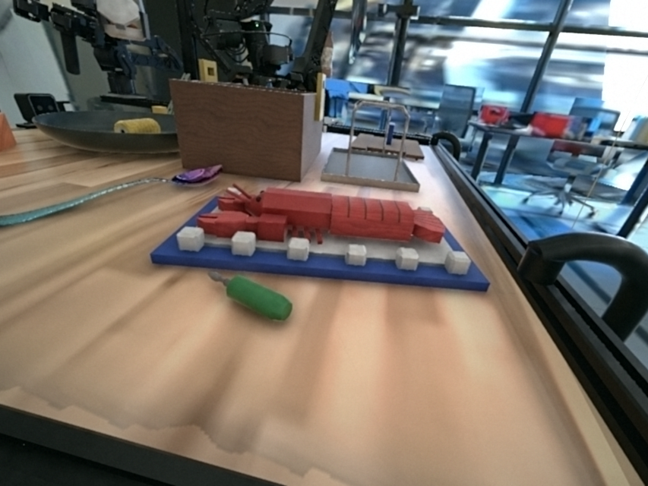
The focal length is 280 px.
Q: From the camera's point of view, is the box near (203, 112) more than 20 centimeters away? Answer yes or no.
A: Yes.
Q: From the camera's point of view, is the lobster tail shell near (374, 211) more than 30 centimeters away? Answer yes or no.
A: No.
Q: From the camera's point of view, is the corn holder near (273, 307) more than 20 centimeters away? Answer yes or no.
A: No.
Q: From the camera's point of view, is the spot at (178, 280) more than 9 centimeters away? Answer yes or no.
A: Yes.
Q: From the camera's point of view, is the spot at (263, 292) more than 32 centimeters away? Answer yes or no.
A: No.
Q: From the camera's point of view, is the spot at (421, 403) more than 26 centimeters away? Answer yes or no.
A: No.
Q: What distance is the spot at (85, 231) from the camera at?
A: About 22.9 centimeters.
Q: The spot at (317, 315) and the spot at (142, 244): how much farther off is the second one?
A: About 5.4 centimeters.
